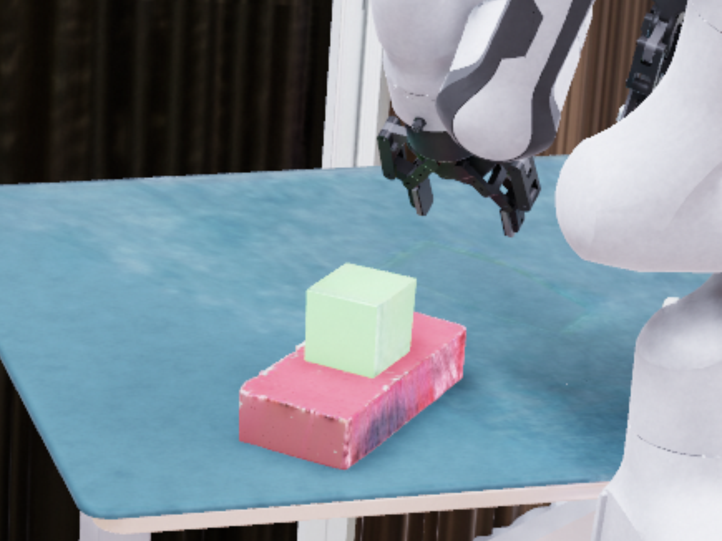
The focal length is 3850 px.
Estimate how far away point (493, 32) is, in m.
3.046
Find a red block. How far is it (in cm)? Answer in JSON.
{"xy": [311, 397], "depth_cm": 330.5}
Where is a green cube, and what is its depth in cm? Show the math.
Location: (359, 341)
Opposite edges: (305, 315), (411, 325)
Apparent size = √((411 − 305)² + (325 − 315)²) = 106 px
Physical size ≈ 9.8 cm
Distance = focal length × physical size / apparent size = 3850 × 9.8 / 106 = 355.9 cm
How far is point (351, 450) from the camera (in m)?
3.284
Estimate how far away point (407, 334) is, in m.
3.381
